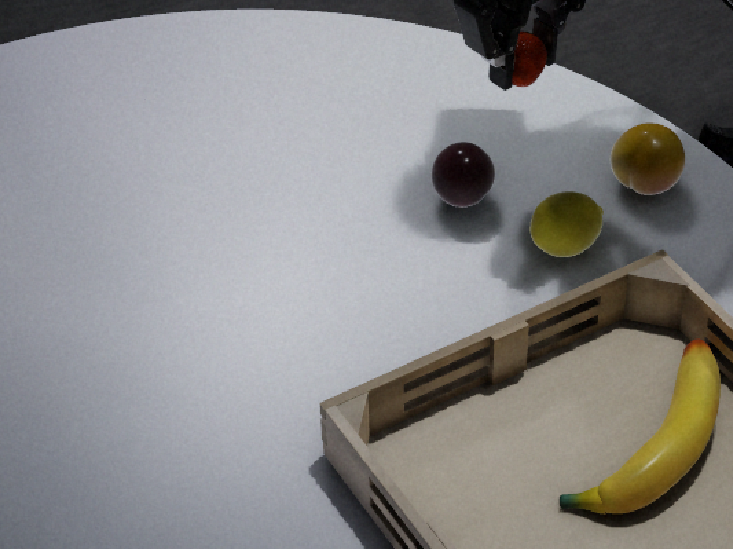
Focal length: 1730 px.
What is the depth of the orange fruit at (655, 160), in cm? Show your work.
True size ≈ 6.1 cm
Opposite edges: (616, 141), (681, 174)
Apparent size = √((681 − 616)² + (174 − 141)²) = 73 px
Distance = focal length × true size ÷ apparent size = 1730 × 6.1 ÷ 73 = 144.6 cm
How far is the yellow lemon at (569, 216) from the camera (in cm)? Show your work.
True size ≈ 5.4 cm
Opposite edges: (551, 254), (581, 193)
Apparent size = √((581 − 551)² + (254 − 193)²) = 68 px
Distance = focal length × true size ÷ apparent size = 1730 × 5.4 ÷ 68 = 137.4 cm
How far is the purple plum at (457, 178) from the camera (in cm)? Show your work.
True size ≈ 5.2 cm
Opposite edges: (440, 196), (485, 151)
Apparent size = √((485 − 440)² + (196 − 151)²) = 64 px
Distance = focal length × true size ÷ apparent size = 1730 × 5.2 ÷ 64 = 140.6 cm
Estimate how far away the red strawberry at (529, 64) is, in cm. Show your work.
True size ≈ 4.5 cm
Opposite edges: (527, 86), (532, 33)
Apparent size = √((532 − 527)² + (86 − 33)²) = 53 px
Distance = focal length × true size ÷ apparent size = 1730 × 4.5 ÷ 53 = 146.9 cm
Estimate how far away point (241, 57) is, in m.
1.578
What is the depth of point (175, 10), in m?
2.913
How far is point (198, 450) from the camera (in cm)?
124.3
